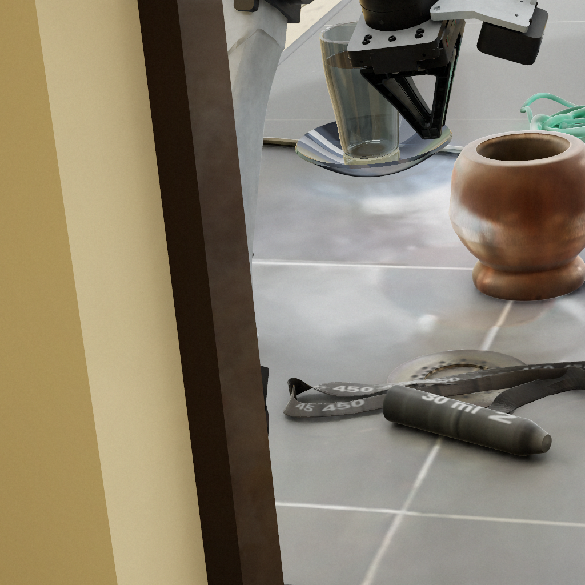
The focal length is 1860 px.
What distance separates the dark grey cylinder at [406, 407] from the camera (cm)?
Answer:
122 centimeters
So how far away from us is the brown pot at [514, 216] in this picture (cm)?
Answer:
137 centimeters
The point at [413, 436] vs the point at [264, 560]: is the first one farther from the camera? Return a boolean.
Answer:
true
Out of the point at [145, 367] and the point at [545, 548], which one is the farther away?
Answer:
the point at [545, 548]
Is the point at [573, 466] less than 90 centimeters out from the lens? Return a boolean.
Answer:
false
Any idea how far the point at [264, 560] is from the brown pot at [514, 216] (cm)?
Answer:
75 centimeters
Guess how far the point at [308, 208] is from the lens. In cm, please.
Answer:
166 centimeters
